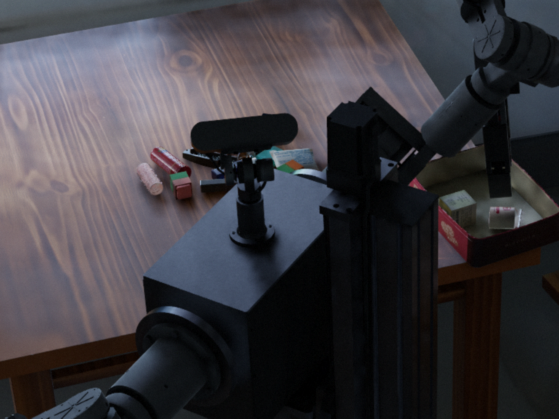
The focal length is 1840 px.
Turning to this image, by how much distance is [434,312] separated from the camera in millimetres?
2656

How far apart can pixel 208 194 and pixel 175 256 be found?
27.60 inches

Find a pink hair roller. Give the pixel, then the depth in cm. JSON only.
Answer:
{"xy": [149, 174], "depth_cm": 339.5}

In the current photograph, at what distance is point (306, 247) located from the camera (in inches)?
106.17

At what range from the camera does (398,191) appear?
100.59 inches

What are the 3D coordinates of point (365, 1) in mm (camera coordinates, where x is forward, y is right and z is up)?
(3929, 184, 445)

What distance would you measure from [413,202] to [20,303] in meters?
0.902

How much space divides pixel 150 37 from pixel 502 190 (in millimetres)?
1003

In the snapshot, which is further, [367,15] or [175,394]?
[367,15]

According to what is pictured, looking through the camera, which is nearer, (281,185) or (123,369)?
(281,185)

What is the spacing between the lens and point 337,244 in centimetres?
254.2

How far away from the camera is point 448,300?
3364mm

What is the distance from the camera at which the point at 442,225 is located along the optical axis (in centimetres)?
323.8

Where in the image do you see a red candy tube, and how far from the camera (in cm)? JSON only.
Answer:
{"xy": [171, 165], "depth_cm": 341.7}

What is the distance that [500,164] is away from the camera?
123.62 inches

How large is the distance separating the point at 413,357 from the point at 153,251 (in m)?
0.762

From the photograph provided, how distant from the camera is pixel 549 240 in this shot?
3.218 m

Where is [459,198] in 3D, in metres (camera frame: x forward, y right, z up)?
(3.262, 0.319, 0.020)

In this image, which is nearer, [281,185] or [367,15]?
[281,185]
